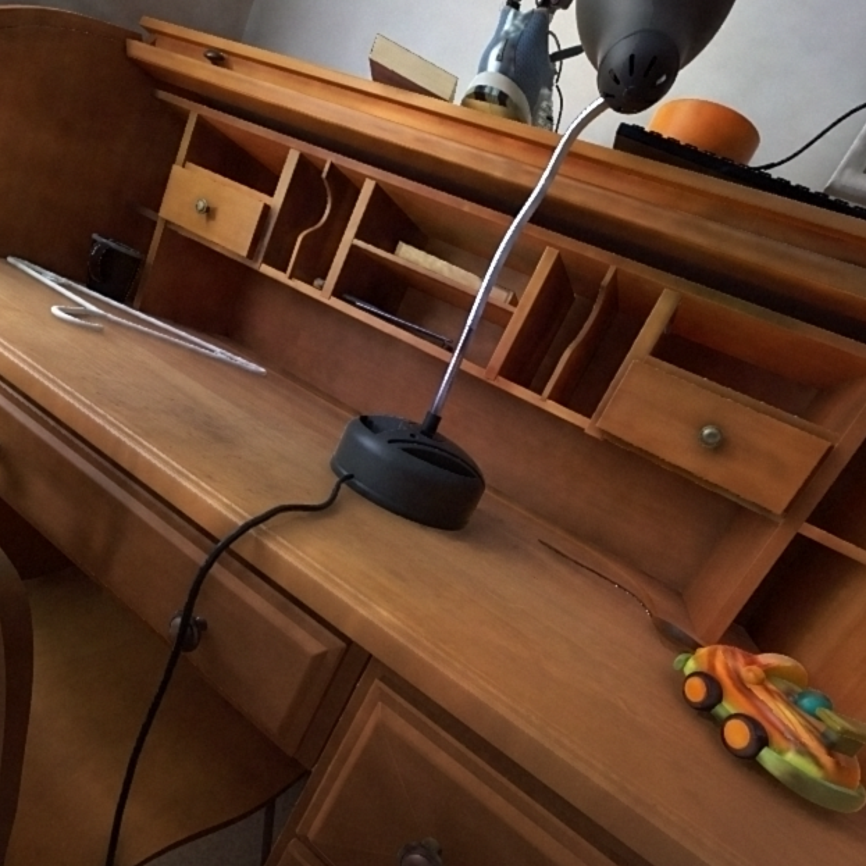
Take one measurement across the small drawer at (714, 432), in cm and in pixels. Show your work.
Actual size ≈ 8.2 cm
Edges: (695, 473), (730, 400)
Apparent size = √((730 - 695)² + (473 - 400)²) = 81 px
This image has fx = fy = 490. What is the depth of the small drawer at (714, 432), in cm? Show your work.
Depth = focal length × actual size / apparent size = 490 × 8.2 / 81 = 49.6 cm
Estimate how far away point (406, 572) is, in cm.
37.0
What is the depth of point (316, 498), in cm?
42.5
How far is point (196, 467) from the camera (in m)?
0.37
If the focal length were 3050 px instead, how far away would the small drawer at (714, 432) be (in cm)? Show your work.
Depth = focal length × actual size / apparent size = 3050 × 8.2 / 81 = 308.8 cm
